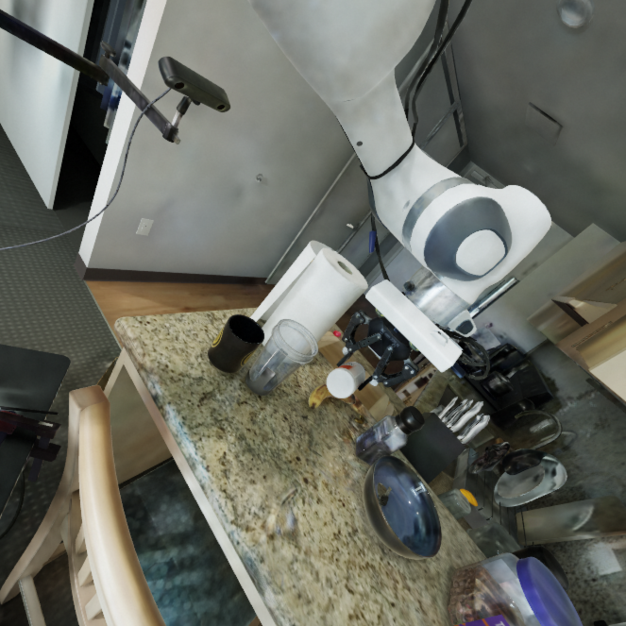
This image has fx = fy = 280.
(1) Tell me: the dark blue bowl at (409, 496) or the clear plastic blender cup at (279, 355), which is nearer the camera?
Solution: clear plastic blender cup
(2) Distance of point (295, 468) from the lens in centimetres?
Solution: 52.4
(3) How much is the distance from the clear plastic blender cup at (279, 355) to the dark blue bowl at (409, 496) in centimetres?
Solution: 44.6
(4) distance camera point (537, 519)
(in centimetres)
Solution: 97.6
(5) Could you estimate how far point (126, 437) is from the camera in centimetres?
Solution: 83.9
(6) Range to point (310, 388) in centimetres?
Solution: 72.3
